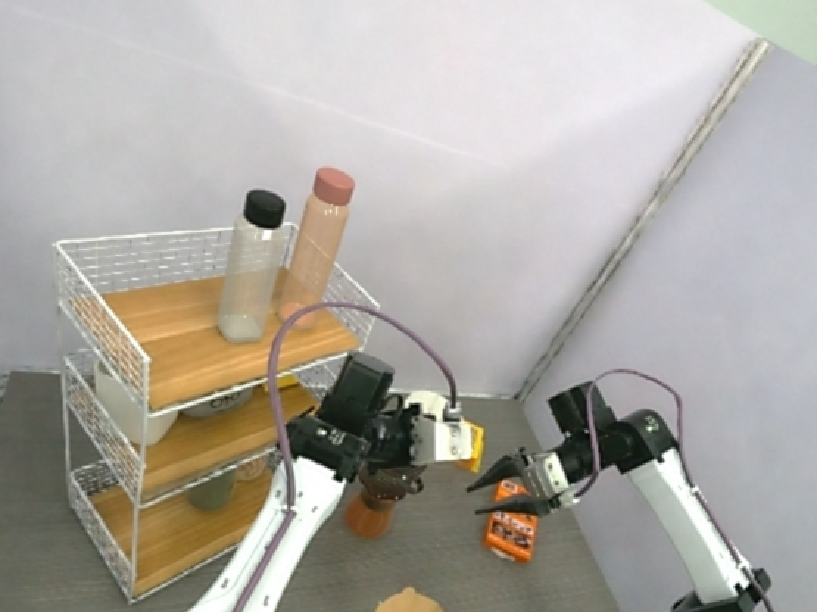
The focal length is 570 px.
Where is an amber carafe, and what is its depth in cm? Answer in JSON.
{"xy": [362, 508], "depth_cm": 101.8}
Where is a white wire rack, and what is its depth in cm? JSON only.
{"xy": [117, 321], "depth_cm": 55.4}
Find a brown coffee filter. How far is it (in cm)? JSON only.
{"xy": [415, 609], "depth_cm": 75.8}
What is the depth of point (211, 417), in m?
0.798
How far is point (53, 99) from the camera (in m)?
0.760
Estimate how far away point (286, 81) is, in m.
0.834
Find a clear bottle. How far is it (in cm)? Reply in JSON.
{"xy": [245, 314], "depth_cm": 66.7}
